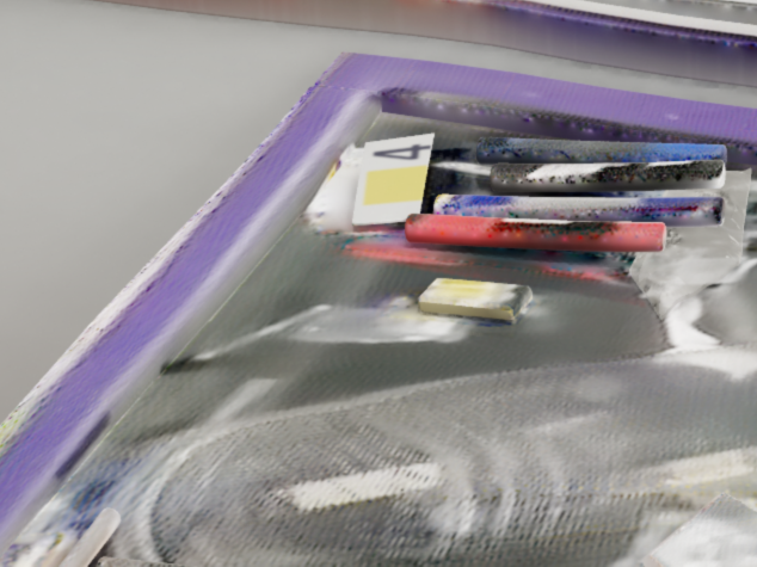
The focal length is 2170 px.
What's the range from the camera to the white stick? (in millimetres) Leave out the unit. 1027
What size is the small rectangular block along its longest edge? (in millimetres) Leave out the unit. 58
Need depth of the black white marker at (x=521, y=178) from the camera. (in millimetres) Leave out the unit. 1273
